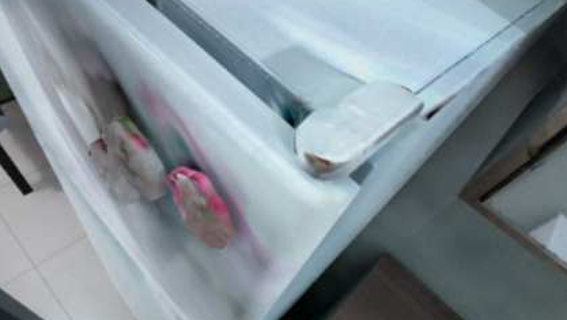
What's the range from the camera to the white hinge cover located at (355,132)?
Depth: 16.6 cm.
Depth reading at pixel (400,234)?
Approximately 103.2 cm.
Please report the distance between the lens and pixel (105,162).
It's about 29.0 cm away.
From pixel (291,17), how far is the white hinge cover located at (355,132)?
My estimate is 13.0 cm.
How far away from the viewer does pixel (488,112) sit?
Looks like 70.6 cm.
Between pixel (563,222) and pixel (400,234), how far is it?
Straight line: 68.0 cm.
